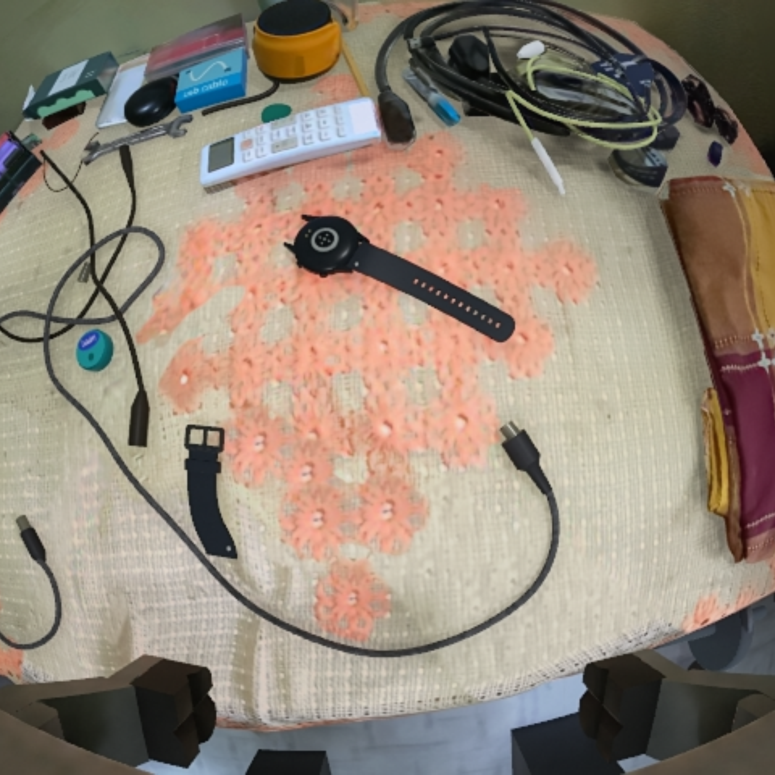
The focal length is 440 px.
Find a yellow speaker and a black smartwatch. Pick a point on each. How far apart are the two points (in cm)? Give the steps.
Yellow speaker: pixel (304, 42), depth ≈ 28.4 cm
Black smartwatch: pixel (343, 252), depth ≈ 28.2 cm
Gap across the image ≈ 20.1 cm
Depth gap = 28.4 - 28.2 = 0.2 cm
Distance = sqrt(gap across the image^2 + depth gap^2) = sqrt(20.1^2 + 0.2^2) = 20.1 cm
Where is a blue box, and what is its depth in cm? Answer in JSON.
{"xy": [202, 84], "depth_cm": 31.4}
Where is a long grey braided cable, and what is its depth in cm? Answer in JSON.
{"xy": [522, 457], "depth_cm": 25.0}
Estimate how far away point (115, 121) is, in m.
0.33
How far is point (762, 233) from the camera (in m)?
0.25
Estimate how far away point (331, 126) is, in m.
0.30
